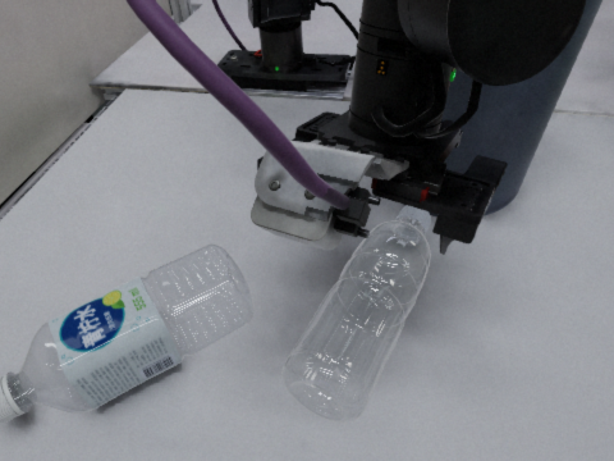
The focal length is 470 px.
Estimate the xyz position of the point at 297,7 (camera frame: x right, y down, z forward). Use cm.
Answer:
(-1.2, -29.3, 61.4)

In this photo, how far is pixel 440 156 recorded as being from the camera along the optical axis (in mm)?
264

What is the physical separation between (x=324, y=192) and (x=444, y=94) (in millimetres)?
94

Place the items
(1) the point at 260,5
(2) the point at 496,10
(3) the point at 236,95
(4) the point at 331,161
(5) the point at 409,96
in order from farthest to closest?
(1) the point at 260,5 → (5) the point at 409,96 → (4) the point at 331,161 → (2) the point at 496,10 → (3) the point at 236,95

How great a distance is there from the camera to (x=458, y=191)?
10.59 inches

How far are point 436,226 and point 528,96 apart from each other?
20.1cm

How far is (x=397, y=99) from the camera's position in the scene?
0.256 metres

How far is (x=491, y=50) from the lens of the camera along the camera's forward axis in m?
0.181

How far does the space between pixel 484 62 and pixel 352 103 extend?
4.20 inches

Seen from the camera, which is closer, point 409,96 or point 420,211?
point 409,96

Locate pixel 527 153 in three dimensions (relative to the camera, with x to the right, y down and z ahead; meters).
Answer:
(0.209, -0.074, 0.444)

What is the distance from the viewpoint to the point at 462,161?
1.418ft

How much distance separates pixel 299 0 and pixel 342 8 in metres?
0.351

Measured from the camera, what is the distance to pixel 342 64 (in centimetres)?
68.8

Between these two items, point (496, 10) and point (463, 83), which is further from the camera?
point (463, 83)

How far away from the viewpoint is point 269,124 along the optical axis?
0.483 ft

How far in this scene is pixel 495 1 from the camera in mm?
171
